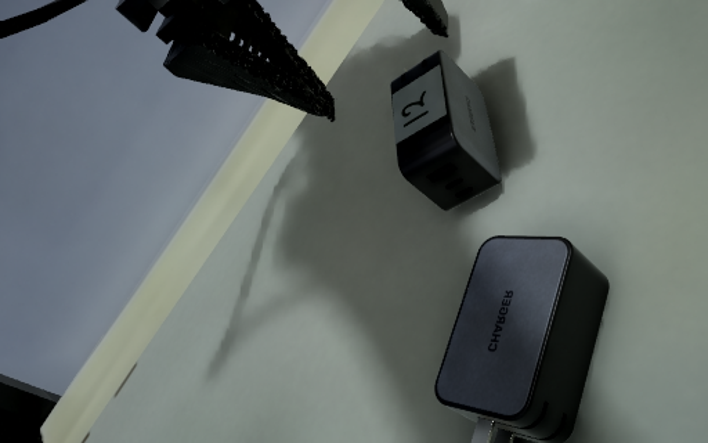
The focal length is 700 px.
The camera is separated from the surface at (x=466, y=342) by 248 mm.
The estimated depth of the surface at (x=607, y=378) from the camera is 239 mm.
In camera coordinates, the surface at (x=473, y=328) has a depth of 249 mm.
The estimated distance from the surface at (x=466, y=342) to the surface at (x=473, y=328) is 5 mm.
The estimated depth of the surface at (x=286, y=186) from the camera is 441 mm.
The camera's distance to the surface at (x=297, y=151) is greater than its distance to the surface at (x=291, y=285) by 66 mm.
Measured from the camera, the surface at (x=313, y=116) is 461 mm away.
